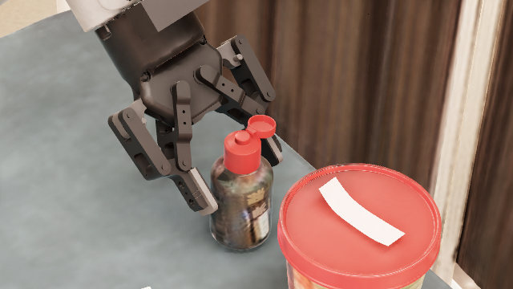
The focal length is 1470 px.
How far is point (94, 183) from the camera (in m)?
1.238
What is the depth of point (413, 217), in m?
1.043
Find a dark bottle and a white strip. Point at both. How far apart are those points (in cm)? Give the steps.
Dark bottle: at (239, 179), depth ≈ 113.7 cm
White strip: at (347, 204), depth ≈ 104.3 cm
Gap in the image plane ≈ 7.9 cm
Depth gap = 113.7 − 104.3 = 9.4 cm
Total distance = √(gap in the image plane² + depth gap²) = √(7.9² + 9.4²) = 12.3 cm
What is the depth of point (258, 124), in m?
1.150
